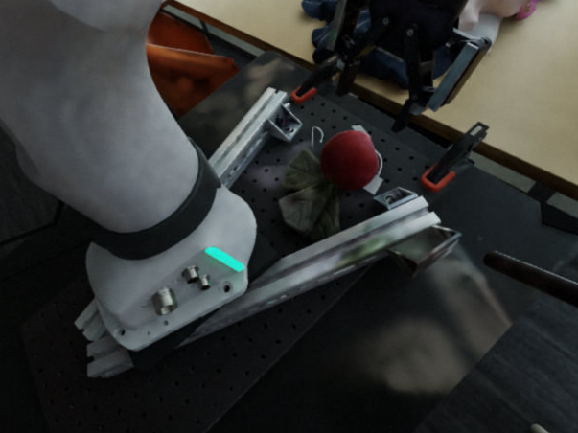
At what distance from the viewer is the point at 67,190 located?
0.674 feet

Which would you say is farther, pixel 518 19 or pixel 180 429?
pixel 518 19

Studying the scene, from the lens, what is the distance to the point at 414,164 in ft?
1.53

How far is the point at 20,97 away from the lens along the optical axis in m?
0.13

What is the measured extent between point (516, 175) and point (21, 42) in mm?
1437

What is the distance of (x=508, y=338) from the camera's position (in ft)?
3.38

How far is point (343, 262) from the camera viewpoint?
0.38m

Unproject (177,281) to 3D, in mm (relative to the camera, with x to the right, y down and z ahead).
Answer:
(-116, 67, 330)

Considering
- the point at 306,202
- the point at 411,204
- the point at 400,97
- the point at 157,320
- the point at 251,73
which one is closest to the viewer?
the point at 157,320

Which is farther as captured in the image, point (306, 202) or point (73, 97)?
point (306, 202)

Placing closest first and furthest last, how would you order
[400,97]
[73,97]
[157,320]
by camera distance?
[73,97] → [157,320] → [400,97]

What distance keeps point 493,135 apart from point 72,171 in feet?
1.75

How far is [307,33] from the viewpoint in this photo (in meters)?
0.69

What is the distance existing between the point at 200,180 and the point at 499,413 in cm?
110.1

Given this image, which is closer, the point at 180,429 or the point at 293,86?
the point at 180,429

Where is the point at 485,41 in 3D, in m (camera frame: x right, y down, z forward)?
(0.160, -0.144, 0.273)

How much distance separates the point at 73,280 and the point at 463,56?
59.6cm

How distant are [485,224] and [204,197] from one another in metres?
0.35

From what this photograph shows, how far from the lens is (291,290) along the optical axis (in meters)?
0.39

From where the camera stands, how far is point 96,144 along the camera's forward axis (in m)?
0.18

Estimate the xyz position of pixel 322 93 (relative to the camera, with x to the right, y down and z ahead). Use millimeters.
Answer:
(59, -221, 578)

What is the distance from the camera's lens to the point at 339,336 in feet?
1.30

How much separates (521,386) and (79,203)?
3.932ft
